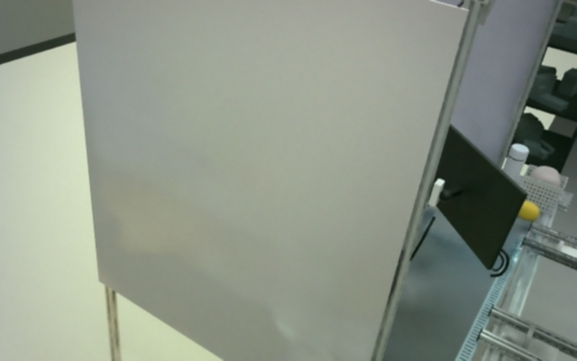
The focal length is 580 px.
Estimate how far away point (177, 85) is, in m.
1.48
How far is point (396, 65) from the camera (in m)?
1.13
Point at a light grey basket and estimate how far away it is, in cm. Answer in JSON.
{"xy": [552, 208], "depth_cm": 232.0}
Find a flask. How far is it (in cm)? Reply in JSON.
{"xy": [516, 165], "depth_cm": 225.1}
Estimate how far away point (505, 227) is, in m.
1.14
